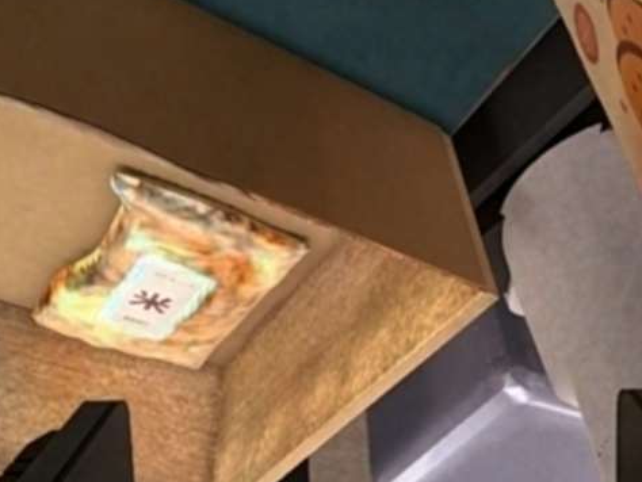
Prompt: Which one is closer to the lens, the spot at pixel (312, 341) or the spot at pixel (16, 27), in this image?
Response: spot at pixel (16, 27)

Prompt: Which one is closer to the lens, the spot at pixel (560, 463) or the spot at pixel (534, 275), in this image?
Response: spot at pixel (534, 275)

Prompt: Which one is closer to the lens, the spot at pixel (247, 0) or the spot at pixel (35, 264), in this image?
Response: spot at pixel (247, 0)

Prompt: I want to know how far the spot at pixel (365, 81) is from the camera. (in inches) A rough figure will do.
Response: 16

